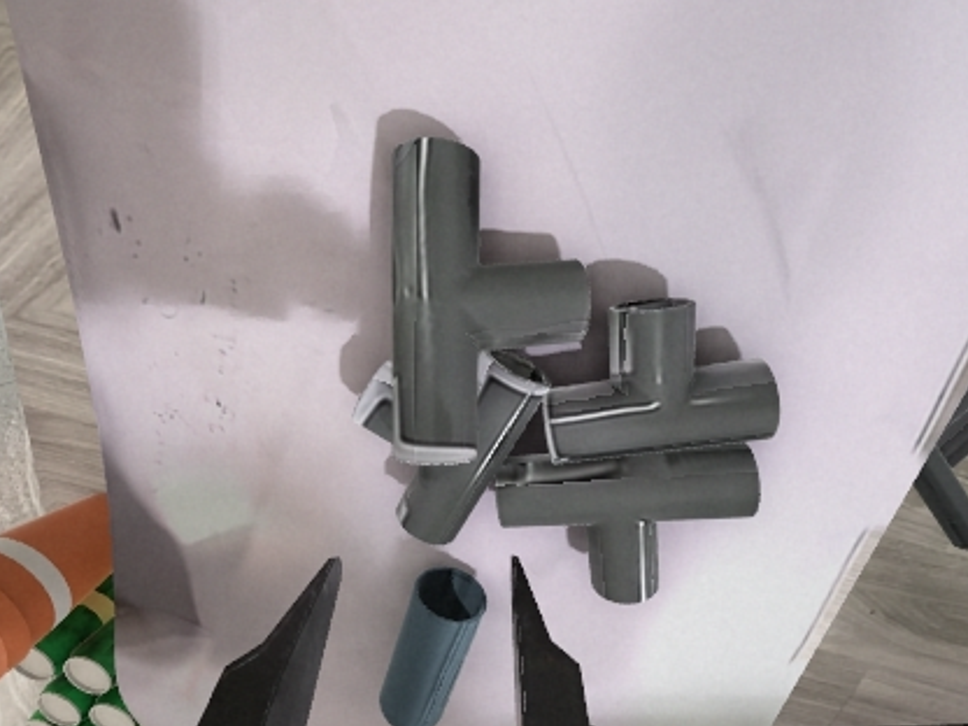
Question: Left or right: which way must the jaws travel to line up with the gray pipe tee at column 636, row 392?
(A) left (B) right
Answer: B

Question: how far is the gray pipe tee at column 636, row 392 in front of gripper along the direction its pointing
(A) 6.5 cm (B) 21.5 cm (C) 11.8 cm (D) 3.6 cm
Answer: A

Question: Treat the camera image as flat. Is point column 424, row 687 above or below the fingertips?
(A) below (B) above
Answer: A

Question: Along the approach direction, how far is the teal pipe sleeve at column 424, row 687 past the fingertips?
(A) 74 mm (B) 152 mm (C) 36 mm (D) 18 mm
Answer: C

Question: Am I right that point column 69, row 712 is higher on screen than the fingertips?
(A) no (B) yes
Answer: A

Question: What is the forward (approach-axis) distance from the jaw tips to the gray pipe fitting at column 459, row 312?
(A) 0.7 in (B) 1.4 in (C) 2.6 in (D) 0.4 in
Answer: C

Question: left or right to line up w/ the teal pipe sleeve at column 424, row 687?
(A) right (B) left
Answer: B

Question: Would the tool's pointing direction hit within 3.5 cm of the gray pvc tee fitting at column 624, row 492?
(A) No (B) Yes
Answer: A

